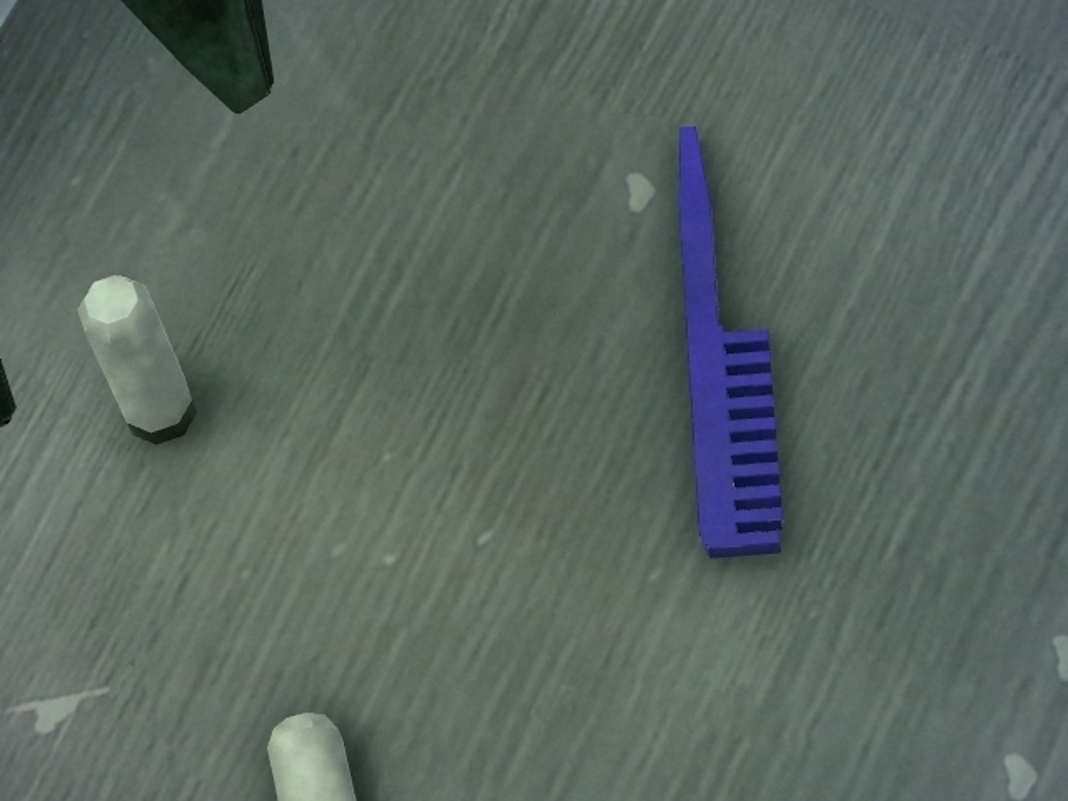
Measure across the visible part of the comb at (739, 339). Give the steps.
True size ≈ 2.0 cm
Edge pixels: (687, 343), (769, 338)
Size in the image = √((769 − 687)² + (343 − 338)²) = 82 px
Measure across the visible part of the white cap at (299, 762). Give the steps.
True size ≈ 1.7 cm
Edge pixels: (272, 768), (345, 753)
Size in the image = √((345 − 272)² + (768 − 753)²) = 75 px
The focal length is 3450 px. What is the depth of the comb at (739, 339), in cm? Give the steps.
Distance = focal length × true size ÷ size in the image = 3450 × 2.0 ÷ 82 = 84.1 cm
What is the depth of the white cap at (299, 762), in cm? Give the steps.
Distance = focal length × true size ÷ size in the image = 3450 × 1.7 ÷ 75 = 78.2 cm
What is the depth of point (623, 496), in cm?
83.4
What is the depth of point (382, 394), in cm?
85.4
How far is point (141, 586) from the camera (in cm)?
83.6
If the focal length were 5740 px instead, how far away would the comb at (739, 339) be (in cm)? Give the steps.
Distance = focal length × true size ÷ size in the image = 5740 × 2.0 ÷ 82 = 140.0 cm
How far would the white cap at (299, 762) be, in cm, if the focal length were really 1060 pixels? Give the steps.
Distance = focal length × true size ÷ size in the image = 1060 × 1.7 ÷ 75 = 24.0 cm
